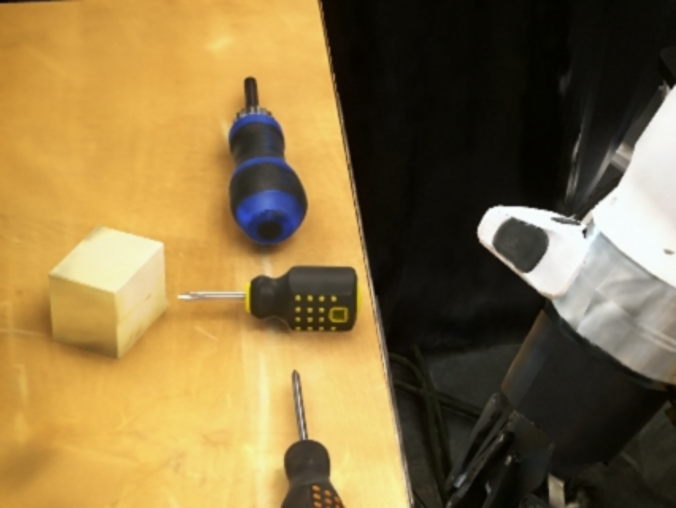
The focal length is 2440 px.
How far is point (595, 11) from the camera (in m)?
2.813
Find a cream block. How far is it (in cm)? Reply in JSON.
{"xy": [119, 284], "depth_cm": 127.9}
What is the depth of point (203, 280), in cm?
136.3
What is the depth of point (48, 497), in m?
1.202
